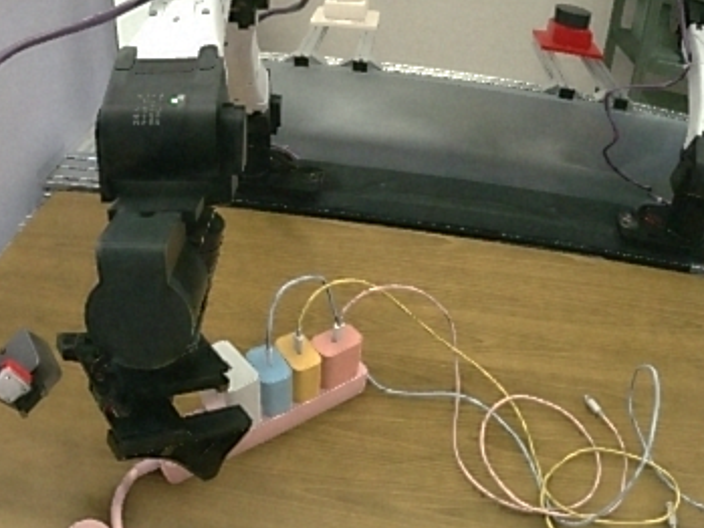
[INFO] the pink power strip at (x=295, y=416) z-depth: 55.3 cm
[INFO] the pink plug at (x=333, y=361) depth from viewpoint: 54.6 cm
[INFO] distance from camera to pixel (x=291, y=258): 76.0 cm
[INFO] pixel (x=297, y=516) distance to camera: 49.2 cm
[INFO] more remote of pixel (x=503, y=212) and pixel (x=115, y=510): Pixel (x=503, y=212)
